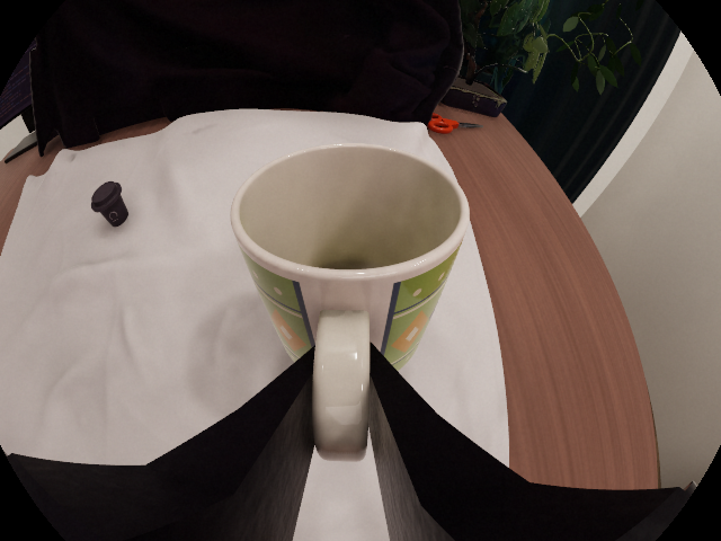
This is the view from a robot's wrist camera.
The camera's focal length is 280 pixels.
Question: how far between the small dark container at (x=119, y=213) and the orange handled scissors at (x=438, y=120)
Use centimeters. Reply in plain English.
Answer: It comes to 42.5 centimetres.

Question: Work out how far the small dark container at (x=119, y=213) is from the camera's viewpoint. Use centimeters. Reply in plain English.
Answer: Around 19.2 centimetres.

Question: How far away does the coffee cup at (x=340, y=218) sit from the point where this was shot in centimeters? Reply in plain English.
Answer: The camera is 14.3 centimetres from the coffee cup at (x=340, y=218).

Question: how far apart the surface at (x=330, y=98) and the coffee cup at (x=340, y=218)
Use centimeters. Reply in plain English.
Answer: Just about 28.7 centimetres.

